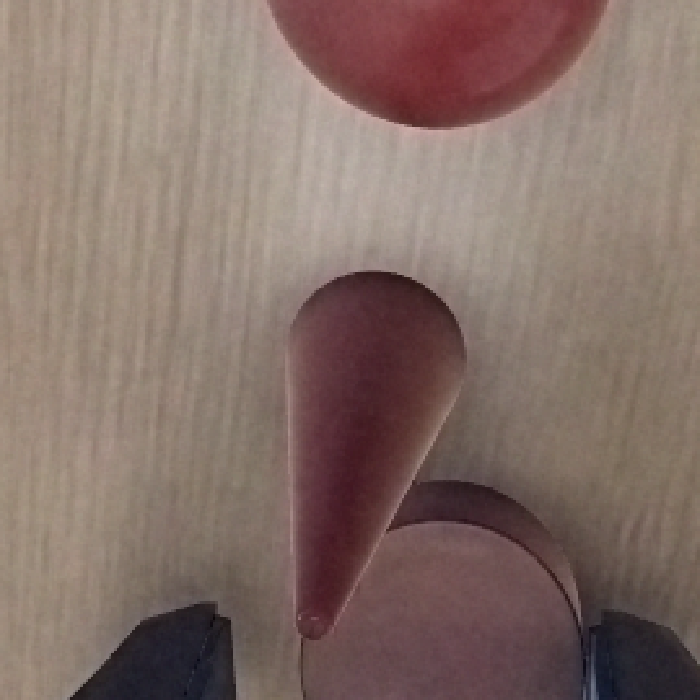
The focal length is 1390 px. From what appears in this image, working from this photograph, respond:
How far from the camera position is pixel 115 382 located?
19.8cm

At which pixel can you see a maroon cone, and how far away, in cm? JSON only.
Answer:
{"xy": [382, 348], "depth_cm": 16.8}

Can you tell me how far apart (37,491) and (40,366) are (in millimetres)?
19

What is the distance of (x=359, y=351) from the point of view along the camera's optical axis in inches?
6.57

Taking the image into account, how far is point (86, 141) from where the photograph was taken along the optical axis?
0.187 meters

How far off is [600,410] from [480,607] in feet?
0.106

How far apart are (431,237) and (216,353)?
0.034 meters

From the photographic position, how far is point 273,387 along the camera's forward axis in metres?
0.196

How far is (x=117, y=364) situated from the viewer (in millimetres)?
197

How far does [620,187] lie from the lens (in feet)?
0.598

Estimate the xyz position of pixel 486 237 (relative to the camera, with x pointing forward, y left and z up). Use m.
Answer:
(0.186, -0.018, 0.015)

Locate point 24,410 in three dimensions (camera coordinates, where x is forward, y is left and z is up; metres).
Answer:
(0.200, 0.045, -0.009)

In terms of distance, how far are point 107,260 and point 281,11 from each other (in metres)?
0.082

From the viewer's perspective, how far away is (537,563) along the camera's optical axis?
185 millimetres

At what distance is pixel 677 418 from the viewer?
0.628 ft
